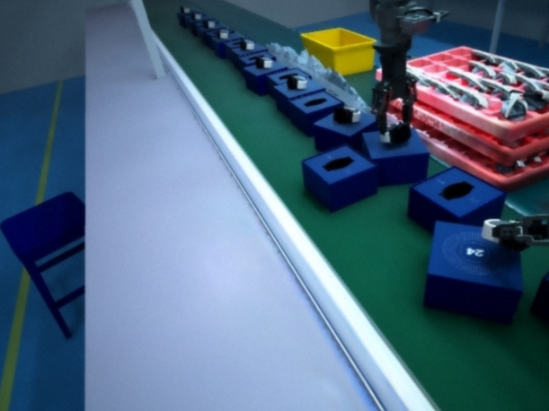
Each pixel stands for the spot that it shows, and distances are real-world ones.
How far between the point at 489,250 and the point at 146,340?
552mm

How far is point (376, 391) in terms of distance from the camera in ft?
1.64

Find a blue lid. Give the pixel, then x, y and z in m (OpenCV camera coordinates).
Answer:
(462, 279), at (0.267, 0.105, 0.535)

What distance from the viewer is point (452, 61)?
3.695ft

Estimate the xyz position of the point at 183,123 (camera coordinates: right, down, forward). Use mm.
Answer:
(-299, -273, 1309)

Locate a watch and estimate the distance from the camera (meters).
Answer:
(394, 135), 0.823 meters

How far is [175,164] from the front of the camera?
3.566ft

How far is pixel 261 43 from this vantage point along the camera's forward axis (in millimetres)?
2042

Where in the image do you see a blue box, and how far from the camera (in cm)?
[351,179], 79.4 cm

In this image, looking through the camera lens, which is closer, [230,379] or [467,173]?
[230,379]

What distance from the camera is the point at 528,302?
574 mm

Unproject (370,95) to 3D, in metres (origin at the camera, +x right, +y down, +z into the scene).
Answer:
(0.332, -0.379, 1.319)

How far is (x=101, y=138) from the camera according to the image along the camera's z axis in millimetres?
1300

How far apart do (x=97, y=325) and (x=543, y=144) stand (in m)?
0.94

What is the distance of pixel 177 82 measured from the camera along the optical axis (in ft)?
5.43

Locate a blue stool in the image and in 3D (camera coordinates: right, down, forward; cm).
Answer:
(55, 229), at (-84.2, 9.2, 154.8)

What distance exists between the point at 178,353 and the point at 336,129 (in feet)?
2.05

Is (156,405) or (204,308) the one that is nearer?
(156,405)

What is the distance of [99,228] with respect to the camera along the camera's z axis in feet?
2.94

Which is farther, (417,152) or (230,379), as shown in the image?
(417,152)

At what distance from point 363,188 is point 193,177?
0.45 meters
